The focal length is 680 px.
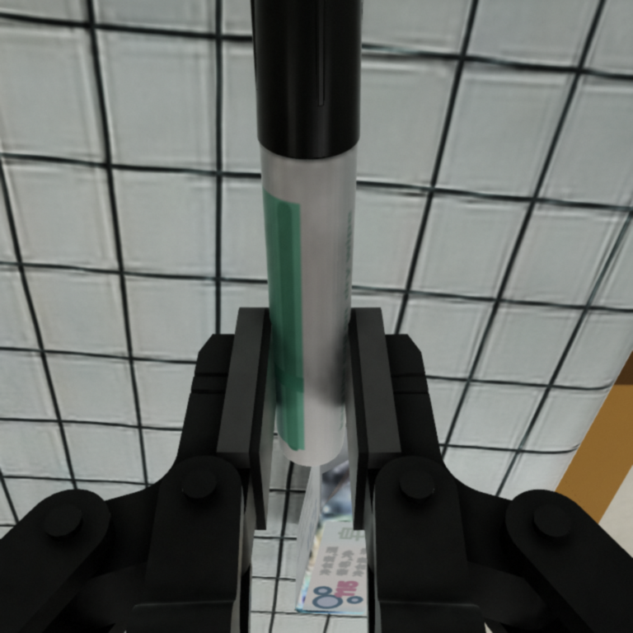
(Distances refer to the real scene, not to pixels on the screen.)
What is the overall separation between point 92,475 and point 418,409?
10.85 inches

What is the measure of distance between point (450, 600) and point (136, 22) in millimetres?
183

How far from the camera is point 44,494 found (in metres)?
0.359

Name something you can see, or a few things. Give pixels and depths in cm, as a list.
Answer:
- white marker [321, 315]: 11.9 cm

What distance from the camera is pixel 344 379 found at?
0.444ft

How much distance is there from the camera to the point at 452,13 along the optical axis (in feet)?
0.653

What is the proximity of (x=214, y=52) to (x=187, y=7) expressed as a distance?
0.015 metres

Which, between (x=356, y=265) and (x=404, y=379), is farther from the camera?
(x=356, y=265)

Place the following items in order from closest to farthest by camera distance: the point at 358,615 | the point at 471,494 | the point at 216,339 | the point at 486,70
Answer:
the point at 471,494
the point at 216,339
the point at 486,70
the point at 358,615

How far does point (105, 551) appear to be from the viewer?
3.67 inches

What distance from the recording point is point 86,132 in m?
0.223

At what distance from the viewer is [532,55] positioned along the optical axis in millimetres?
207

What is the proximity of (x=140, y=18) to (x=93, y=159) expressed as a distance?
0.052 meters

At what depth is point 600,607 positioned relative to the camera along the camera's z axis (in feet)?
0.278

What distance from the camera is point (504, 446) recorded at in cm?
33.3

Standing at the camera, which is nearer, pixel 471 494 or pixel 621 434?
pixel 471 494

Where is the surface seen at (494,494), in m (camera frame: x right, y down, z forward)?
(0.095, 0.095, 0.360)

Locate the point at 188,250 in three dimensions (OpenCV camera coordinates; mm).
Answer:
(-48, -25, 255)
